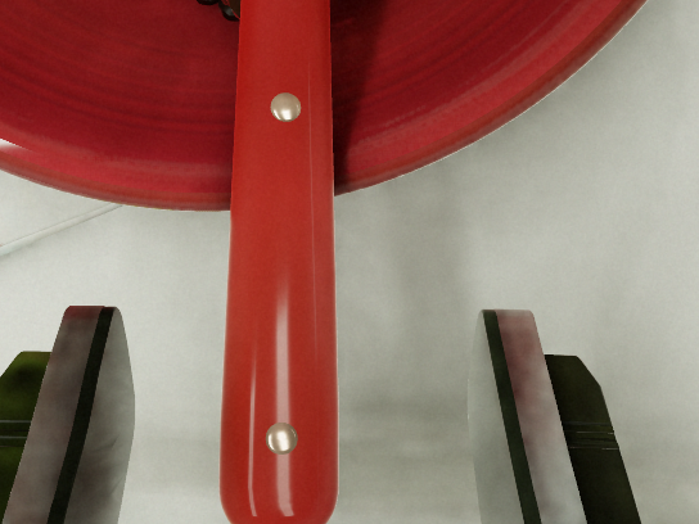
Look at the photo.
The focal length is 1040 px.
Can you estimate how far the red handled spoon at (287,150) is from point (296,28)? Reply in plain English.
It comes to 1.9 cm.
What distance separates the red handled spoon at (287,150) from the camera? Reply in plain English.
I'd estimate 15.6 cm.
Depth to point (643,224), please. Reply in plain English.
23.4 cm or so.
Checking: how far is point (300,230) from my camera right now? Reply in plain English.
I'd say 15.4 cm.
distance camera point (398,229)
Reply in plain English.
23.2 cm.
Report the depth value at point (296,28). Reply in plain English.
The camera is 15.9 cm from point (296,28).
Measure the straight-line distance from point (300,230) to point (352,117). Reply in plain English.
Estimated: 2.7 cm.
